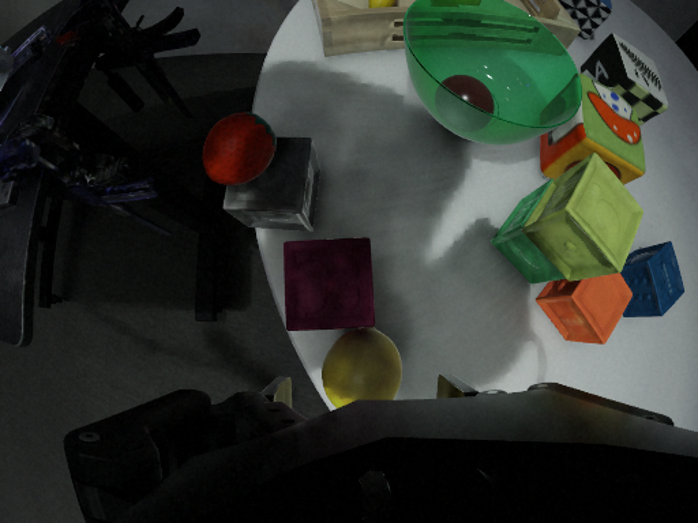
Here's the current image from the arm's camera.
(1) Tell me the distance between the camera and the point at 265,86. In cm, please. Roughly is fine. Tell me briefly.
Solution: The point at 265,86 is at a depth of 27 cm.
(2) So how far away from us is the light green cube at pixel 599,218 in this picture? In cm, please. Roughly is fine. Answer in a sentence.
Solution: The light green cube at pixel 599,218 appears at a camera distance of 14 cm.
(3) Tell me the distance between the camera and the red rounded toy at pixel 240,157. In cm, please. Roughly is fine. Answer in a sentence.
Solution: The red rounded toy at pixel 240,157 lies at roughly 16 cm from the camera.
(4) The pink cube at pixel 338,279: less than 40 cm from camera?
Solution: yes
